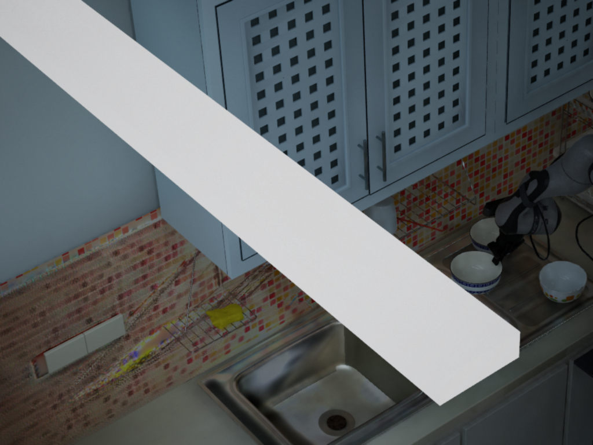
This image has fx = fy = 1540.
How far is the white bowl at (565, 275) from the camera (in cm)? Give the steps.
Real span: about 14.2 cm
Edges: (539, 273), (584, 288)
Span in pixels = sqrt((584 - 539)^2 + (288 - 273)^2) = 47 px
Depth = focal length * real span / span in pixels = 1540 * 14.2 / 47 = 465.3 cm
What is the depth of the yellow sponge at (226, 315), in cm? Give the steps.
Real span: about 9.2 cm
Edges: (211, 320), (243, 311)
Span in pixels = sqrt((243 - 211)^2 + (320 - 311)^2) = 33 px
Depth = focal length * real span / span in pixels = 1540 * 9.2 / 33 = 429.3 cm
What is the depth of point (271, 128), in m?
3.674
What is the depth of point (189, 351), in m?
4.180
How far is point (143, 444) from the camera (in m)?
4.257
